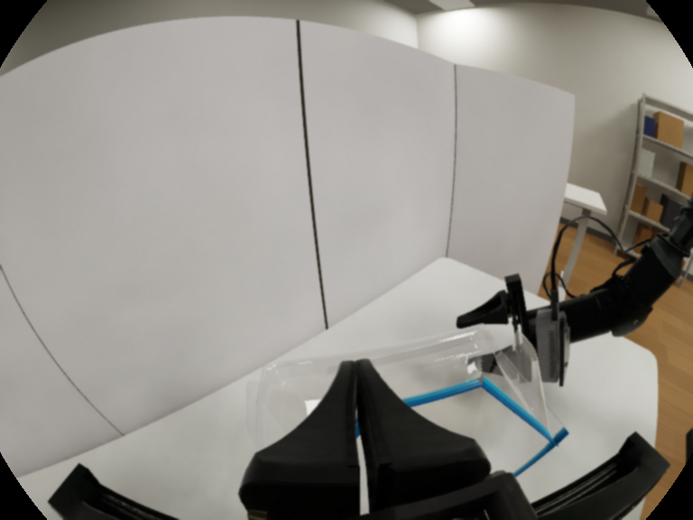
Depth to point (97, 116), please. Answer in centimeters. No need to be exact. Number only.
16
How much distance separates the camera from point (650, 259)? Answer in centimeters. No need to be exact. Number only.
17
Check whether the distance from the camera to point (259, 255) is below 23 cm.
no
